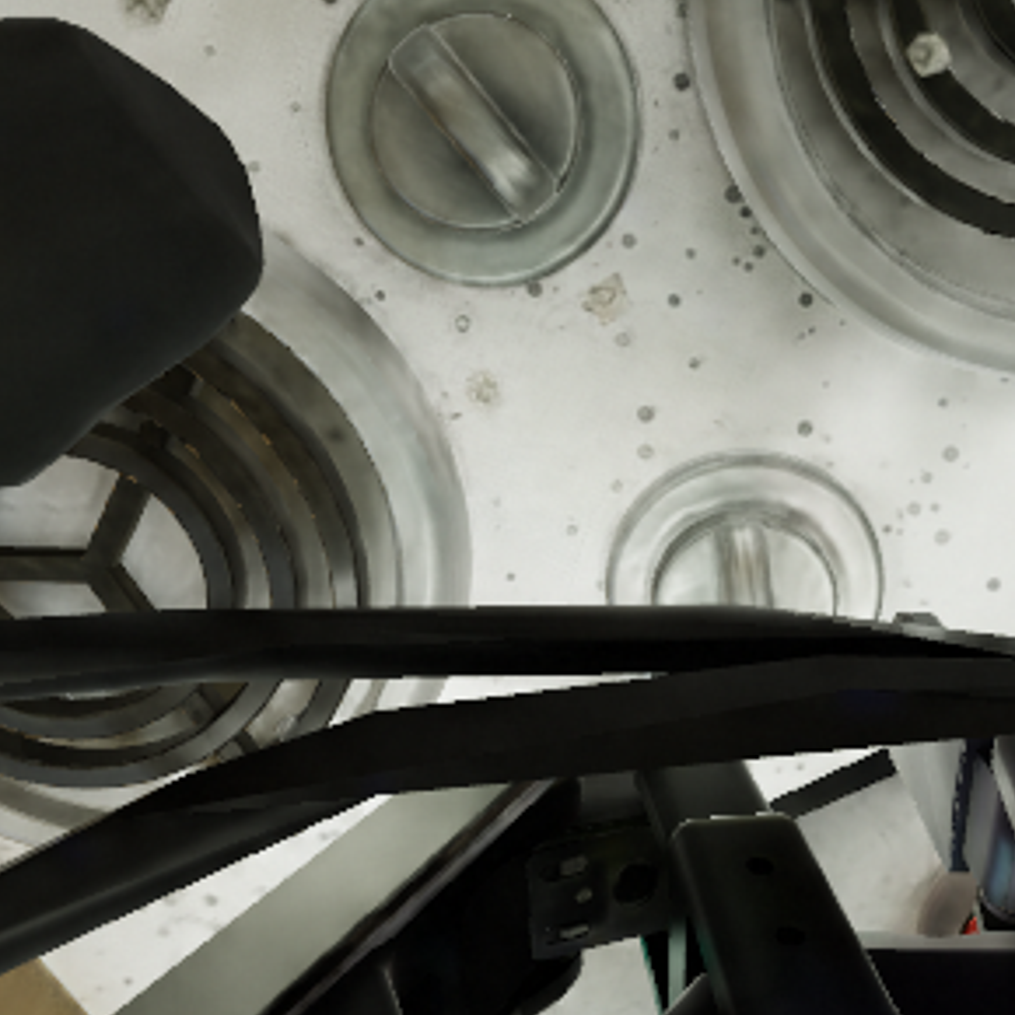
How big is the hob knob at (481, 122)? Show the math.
Real size ~ 3.4 cm
Endpoints: (368, 122), (580, 122)
Apparent size = 580 - 368 = 212 px
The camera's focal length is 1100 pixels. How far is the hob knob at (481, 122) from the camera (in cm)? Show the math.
Distance = focal length * real size / apparent size = 1100 * 3.4 / 212 = 17.6 cm
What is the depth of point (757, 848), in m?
0.10
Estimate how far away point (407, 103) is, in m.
0.18
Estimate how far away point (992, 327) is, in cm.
18.4
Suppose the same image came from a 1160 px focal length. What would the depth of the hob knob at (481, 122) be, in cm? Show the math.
Distance = focal length * real size / apparent size = 1160 * 3.4 / 212 = 18.6 cm
